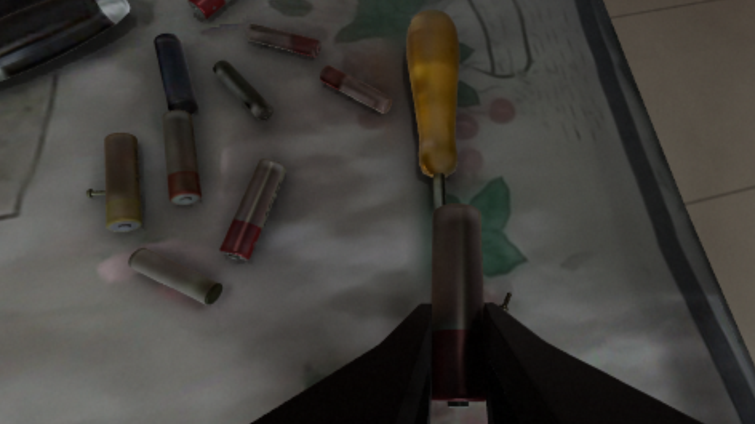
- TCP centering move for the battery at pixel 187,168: 5 inches left / 0 inches up
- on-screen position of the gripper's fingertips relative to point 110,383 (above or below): above
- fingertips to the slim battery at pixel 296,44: 8 inches
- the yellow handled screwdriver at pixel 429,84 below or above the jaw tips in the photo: above
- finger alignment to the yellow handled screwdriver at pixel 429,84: 0 inches left / 2 inches up
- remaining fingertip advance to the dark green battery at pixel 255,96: 6 inches
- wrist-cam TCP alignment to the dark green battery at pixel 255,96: 4 inches left / 2 inches up
